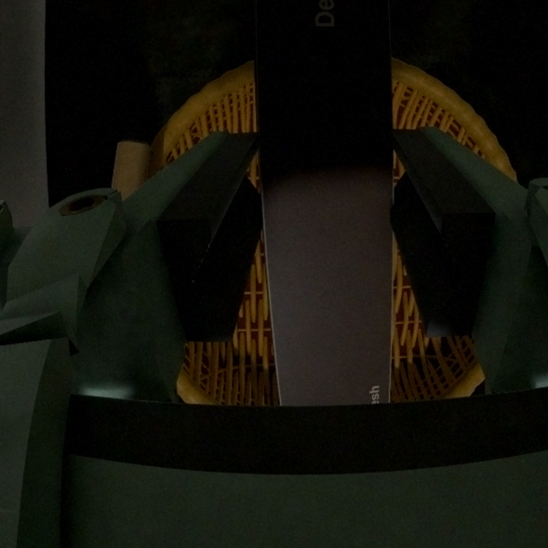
- In this image, which is closer: pixel (x=13, y=181) or pixel (x=387, y=205)?
A) pixel (x=387, y=205)
B) pixel (x=13, y=181)
- A
- Which is nearer to us in this shot, the dark brown box at pixel (x=322, y=48) or pixel (x=460, y=46)?
A) the dark brown box at pixel (x=322, y=48)
B) pixel (x=460, y=46)
- A
- Estimate how far from the lens pixel (x=467, y=367) is.
A) 203 mm
B) 122 mm
- A
- So how far is pixel (x=387, y=205) from the dark brown box at pixel (x=322, y=48)?
A) 7 mm
B) 22 mm
C) 12 mm
D) 40 mm
- D
- What depth would a depth sensor at the camera report for pixel (x=340, y=32)?
A) 41 mm
B) 82 mm
C) 20 mm
- B
- Is pixel (x=350, y=148) out past 70 mm from the camera?
A) Yes
B) No
- A
- What distance is pixel (x=308, y=295) from the camera at?
A) 101 mm
B) 184 mm
- A
